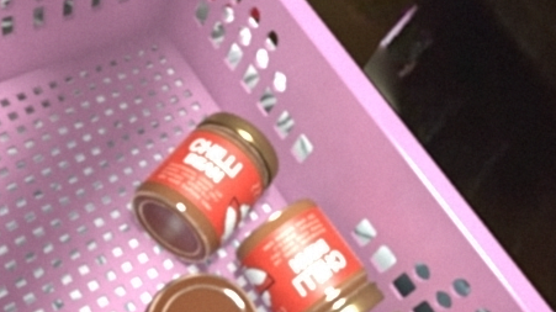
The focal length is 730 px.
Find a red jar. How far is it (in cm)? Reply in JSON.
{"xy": [227, 170], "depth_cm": 34.5}
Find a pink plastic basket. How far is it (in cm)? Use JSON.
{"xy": [353, 137], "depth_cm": 34.5}
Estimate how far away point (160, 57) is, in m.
0.427
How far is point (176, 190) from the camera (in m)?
0.331
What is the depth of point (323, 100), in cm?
35.2
